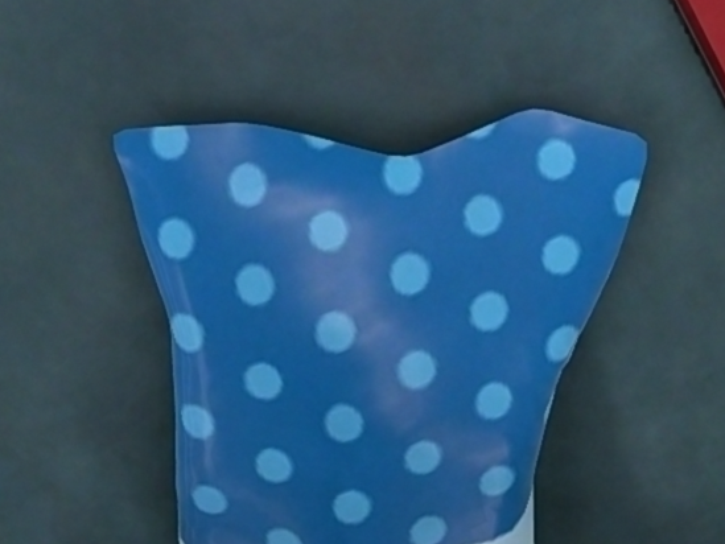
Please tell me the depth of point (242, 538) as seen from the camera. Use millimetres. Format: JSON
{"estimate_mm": 91}
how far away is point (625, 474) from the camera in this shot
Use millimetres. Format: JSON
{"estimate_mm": 104}
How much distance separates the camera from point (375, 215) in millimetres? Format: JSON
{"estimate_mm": 79}
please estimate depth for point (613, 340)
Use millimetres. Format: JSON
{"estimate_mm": 95}
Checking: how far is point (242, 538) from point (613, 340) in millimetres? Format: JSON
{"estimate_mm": 56}
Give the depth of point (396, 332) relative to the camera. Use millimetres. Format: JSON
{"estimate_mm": 80}
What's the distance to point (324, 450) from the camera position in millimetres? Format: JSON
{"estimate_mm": 83}
